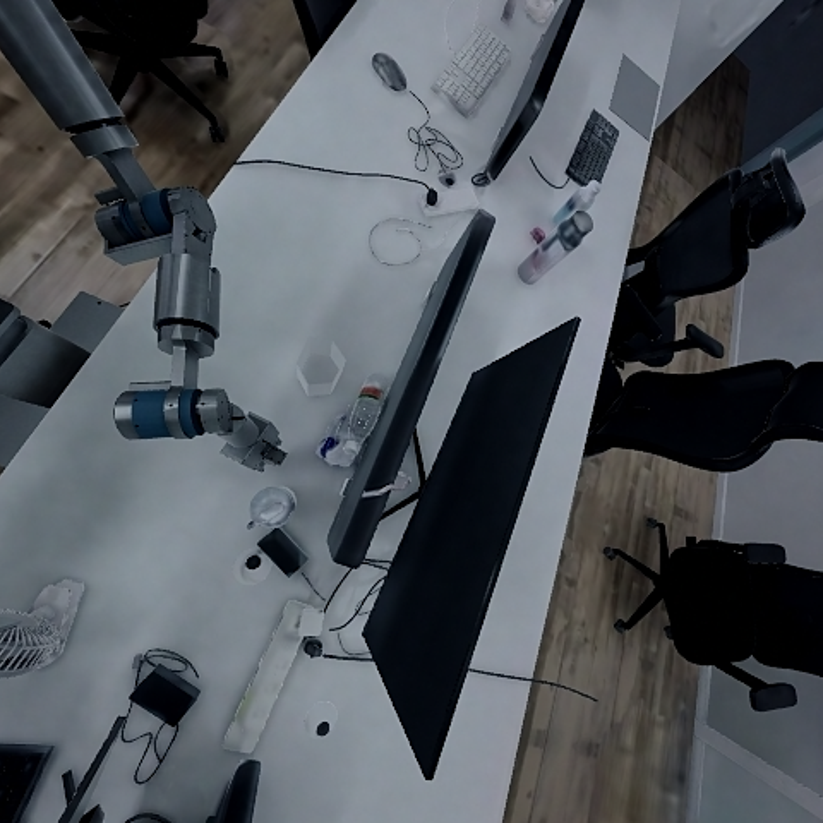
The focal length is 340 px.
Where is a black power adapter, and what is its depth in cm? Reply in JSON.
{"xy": [270, 544], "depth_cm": 73.0}
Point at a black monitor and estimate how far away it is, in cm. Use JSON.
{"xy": [491, 458], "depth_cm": 57.8}
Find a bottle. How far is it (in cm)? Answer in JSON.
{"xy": [564, 230], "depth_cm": 93.9}
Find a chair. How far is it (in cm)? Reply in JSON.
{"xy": [715, 578], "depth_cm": 162.1}
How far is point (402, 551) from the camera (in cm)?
71.7
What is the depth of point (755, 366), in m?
1.201
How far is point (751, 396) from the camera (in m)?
1.140
